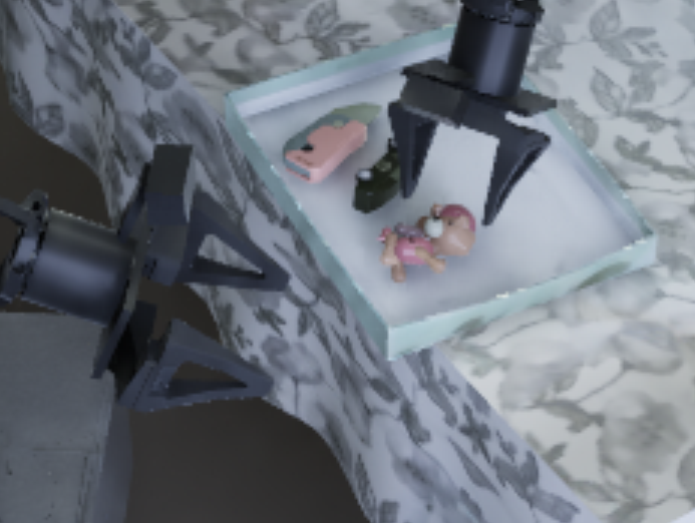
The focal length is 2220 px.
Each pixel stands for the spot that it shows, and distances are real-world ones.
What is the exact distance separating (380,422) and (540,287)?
0.643 feet

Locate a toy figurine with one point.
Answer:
[452,235]

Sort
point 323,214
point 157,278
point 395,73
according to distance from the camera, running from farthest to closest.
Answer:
1. point 395,73
2. point 323,214
3. point 157,278

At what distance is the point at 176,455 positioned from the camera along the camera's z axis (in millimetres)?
2532

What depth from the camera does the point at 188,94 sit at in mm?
1865

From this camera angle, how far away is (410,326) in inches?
63.47

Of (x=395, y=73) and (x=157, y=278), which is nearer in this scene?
(x=157, y=278)

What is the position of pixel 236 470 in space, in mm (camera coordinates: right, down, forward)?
(-126, 236, 2517)

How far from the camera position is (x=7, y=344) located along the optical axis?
232.1 centimetres

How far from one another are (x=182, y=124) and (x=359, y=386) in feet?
0.96

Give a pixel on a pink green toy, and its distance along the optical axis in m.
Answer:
[332,139], 1.773 m

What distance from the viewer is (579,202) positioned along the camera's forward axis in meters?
1.75

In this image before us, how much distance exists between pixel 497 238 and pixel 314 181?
155 millimetres

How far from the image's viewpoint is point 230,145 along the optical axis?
182.6cm

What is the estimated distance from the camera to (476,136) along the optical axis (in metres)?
1.80

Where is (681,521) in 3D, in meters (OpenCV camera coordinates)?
(0.231, 0.180, 1.527)

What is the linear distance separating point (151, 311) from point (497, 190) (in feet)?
1.21

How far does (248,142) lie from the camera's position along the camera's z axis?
5.807ft
